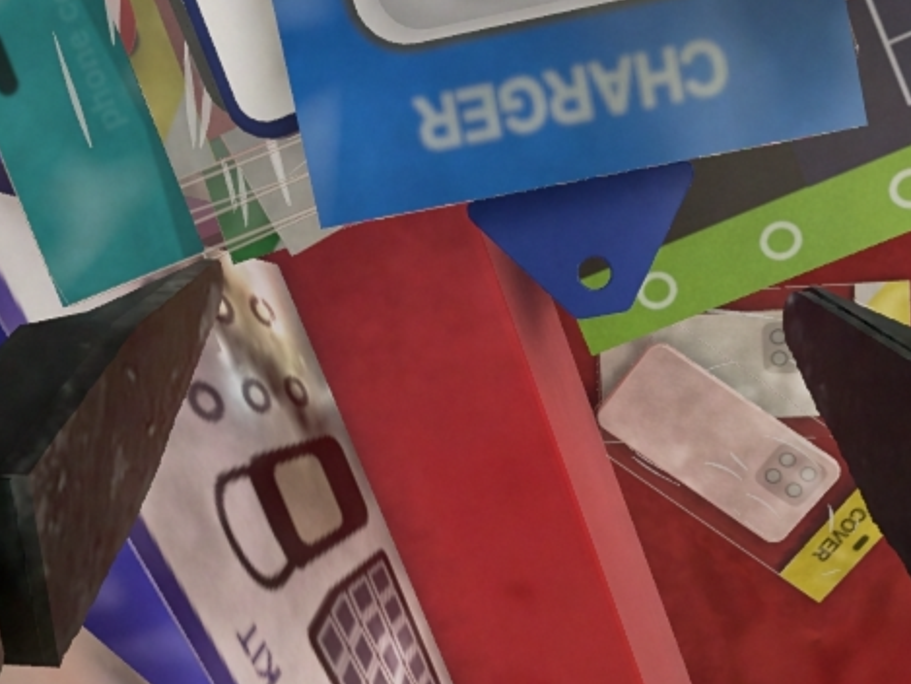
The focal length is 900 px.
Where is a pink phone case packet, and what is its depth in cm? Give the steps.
Location: (807, 539)
Edge pixels: (621, 375), (870, 547)
Span in pixels = sqrt((870 - 621)**2 + (547 - 375)**2) = 303 px
Real span ~ 21.5 cm
Depth = focal length * real span / span in pixels = 900 * 21.5 / 303 = 63.9 cm
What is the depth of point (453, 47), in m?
0.149
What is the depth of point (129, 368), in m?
0.092
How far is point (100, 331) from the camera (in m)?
0.093
